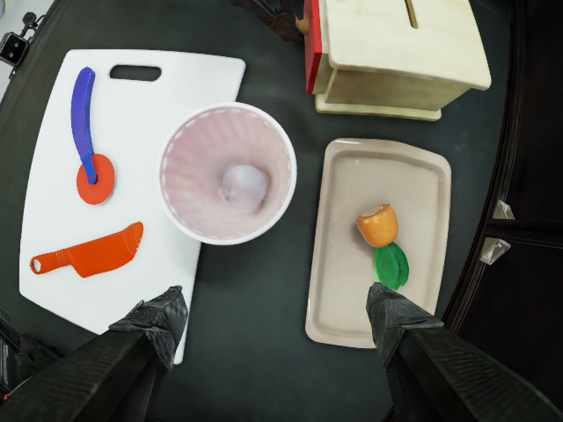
est. distance the toy carrot located at 382,236 to the blue handled utensil located at 95,170 (mm): 319
viewer distance to the toy carrot located at 382,236 (mm): 266
lens-to-orange utensil located at 114,254 distance (mm): 292
